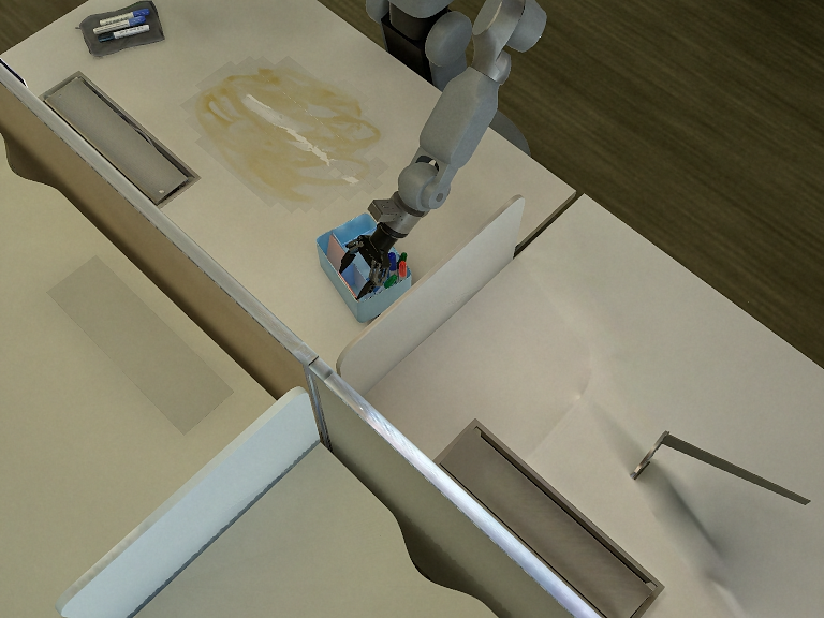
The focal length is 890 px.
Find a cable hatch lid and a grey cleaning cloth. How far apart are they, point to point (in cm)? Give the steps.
Cable hatch lid: pixel (149, 160), depth: about 221.9 cm
Grey cleaning cloth: pixel (86, 26), depth: about 242.4 cm
Offset across the image: about 46.1 cm
Depth offset = 242.4 - 221.9 = 20.5 cm
Total distance = sqrt(offset across the image^2 + depth offset^2) = sqrt(46.1^2 + 20.5^2) = 50.5 cm
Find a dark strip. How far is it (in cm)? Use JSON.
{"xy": [699, 454], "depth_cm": 165.2}
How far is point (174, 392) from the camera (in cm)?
194.0
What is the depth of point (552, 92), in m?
3.38
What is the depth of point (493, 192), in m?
2.18
